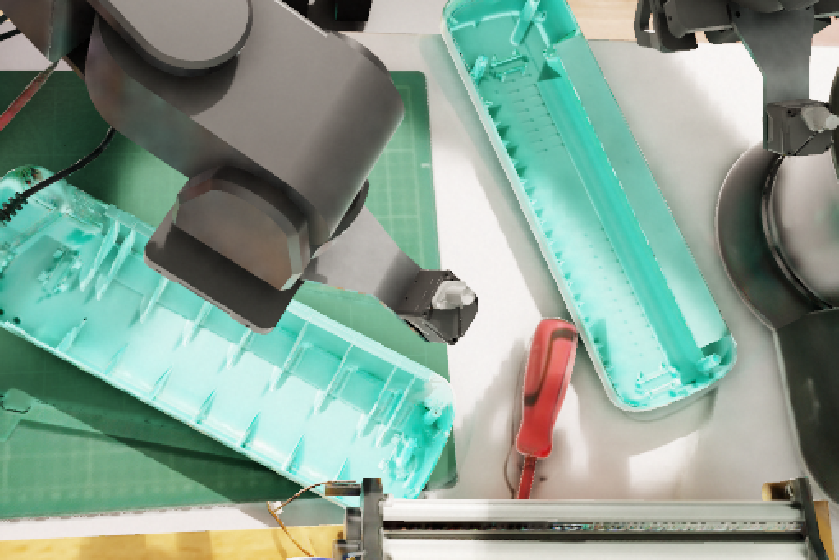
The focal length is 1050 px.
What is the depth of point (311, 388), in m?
0.696
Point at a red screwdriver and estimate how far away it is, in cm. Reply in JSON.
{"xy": [542, 365], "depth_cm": 70.1}
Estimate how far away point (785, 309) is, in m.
0.743
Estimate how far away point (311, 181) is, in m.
0.362
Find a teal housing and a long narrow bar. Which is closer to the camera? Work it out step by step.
Teal housing: at (572, 104), depth ≈ 79.7 cm
Long narrow bar: at (368, 542), depth ≈ 58.0 cm
Comparison: 58.0 < 79.7
Closer: long narrow bar
